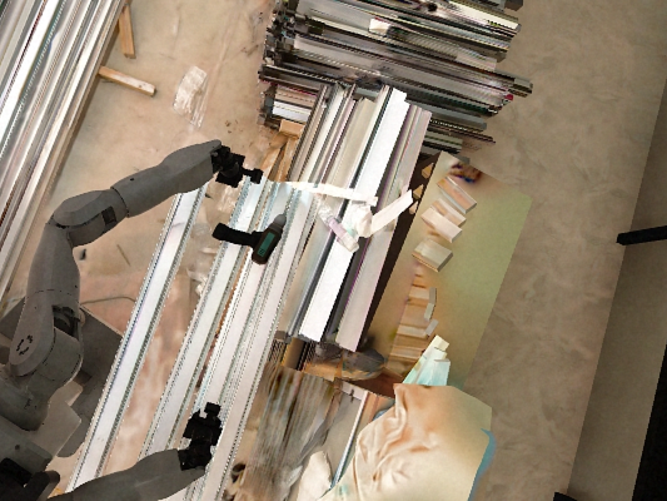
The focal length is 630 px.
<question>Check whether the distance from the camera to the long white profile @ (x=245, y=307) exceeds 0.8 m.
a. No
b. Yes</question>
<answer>b</answer>
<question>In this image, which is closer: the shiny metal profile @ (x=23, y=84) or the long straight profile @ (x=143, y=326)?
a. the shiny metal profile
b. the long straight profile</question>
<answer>b</answer>
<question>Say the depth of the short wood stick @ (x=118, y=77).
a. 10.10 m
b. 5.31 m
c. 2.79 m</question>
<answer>c</answer>
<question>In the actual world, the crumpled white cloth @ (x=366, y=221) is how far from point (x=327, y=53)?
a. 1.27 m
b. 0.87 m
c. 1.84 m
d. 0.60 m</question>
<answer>b</answer>
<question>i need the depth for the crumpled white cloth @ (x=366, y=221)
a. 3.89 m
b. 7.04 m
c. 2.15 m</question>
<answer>c</answer>
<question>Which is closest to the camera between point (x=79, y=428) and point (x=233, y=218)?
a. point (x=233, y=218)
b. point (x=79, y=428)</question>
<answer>a</answer>
